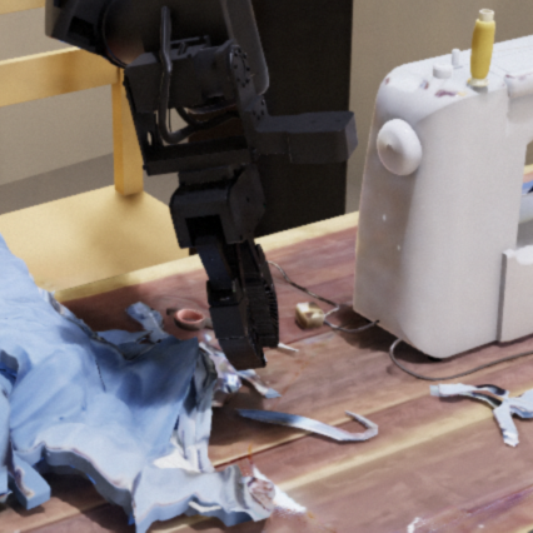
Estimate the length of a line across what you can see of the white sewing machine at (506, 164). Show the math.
Actual size ≈ 28.1 cm
Edges: (506, 41), (506, 341)
Size in pixels = 341 - 41 = 300 px
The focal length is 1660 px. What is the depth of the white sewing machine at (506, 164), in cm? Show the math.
Distance from the camera = focal length · actual size / size in pixels = 1660 · 28.1 / 300 = 155.5 cm
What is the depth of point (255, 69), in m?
1.402
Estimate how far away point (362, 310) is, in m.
1.588
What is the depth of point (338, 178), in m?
2.130
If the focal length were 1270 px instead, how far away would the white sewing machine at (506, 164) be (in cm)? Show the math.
Distance from the camera = focal length · actual size / size in pixels = 1270 · 28.1 / 300 = 119.0 cm
